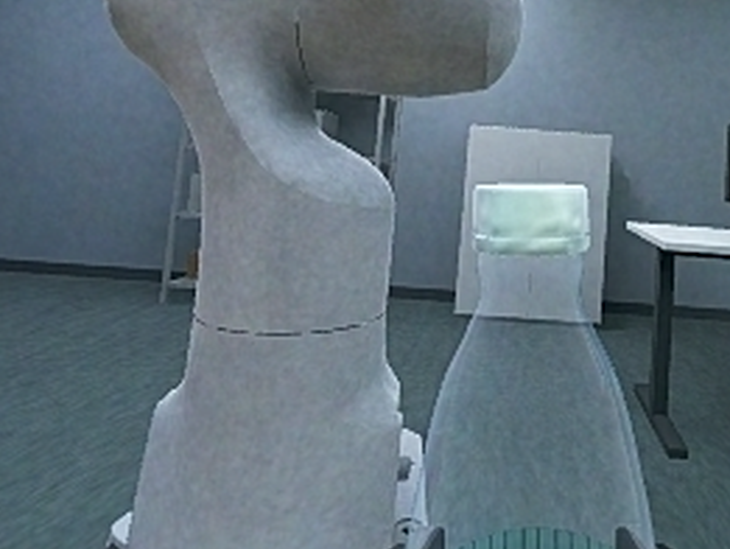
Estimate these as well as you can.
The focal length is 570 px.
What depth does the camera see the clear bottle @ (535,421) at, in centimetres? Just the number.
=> 13.7
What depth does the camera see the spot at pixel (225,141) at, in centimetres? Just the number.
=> 33.8
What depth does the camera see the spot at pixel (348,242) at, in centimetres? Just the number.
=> 34.5
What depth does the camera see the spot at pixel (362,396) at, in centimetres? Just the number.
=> 37.5
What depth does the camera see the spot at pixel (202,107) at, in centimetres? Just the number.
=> 34.0
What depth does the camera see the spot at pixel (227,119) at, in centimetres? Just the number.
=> 33.2
